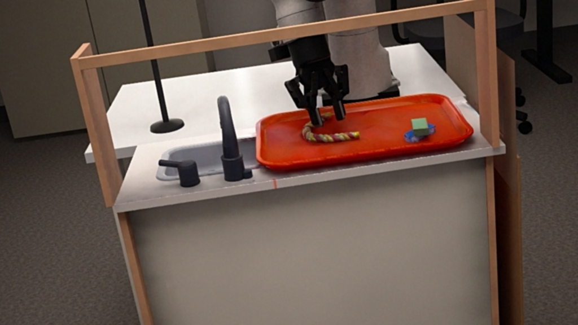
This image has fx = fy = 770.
Tell which is farther away: pixel 240,95 or the tap handle @ 189,180. pixel 240,95
How far does the blue sponge @ 413,139 lie from the point of view of this shot (metres)? 1.45 m
Looking at this photo, would you say pixel 187,180 is nearer to the camera than pixel 153,64? (yes/no) yes
